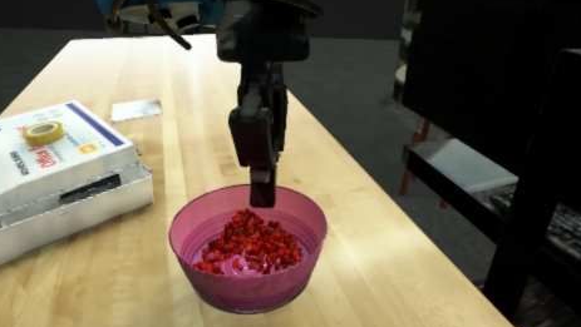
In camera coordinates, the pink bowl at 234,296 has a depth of 268 millimetres.
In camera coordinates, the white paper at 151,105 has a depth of 825 millimetres.
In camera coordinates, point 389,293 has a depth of 389 millimetres.
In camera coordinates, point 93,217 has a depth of 457 millimetres.
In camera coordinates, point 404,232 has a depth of 474 millimetres.
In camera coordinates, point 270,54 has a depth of 293 millimetres.
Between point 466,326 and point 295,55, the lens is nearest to point 295,55.
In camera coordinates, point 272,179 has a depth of 349 millimetres.
